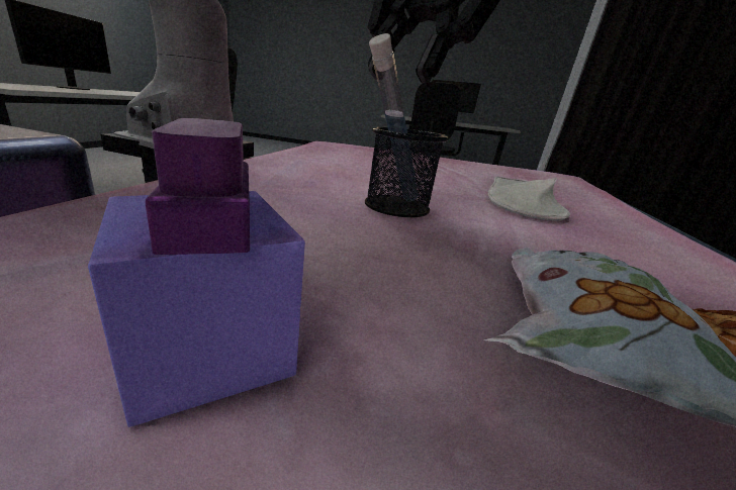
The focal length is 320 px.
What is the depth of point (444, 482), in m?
0.114
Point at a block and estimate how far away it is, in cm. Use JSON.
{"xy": [157, 331], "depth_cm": 10.9}
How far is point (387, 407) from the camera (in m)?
0.139
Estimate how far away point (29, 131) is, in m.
0.493
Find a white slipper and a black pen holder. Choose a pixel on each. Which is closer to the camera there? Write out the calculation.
White slipper: pixel (521, 203), depth ≈ 45.0 cm
Black pen holder: pixel (383, 208), depth ≈ 39.6 cm
Comparison: 39.6 < 45.0
Closer: black pen holder
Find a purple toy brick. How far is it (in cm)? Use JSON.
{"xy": [197, 202], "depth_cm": 9.6}
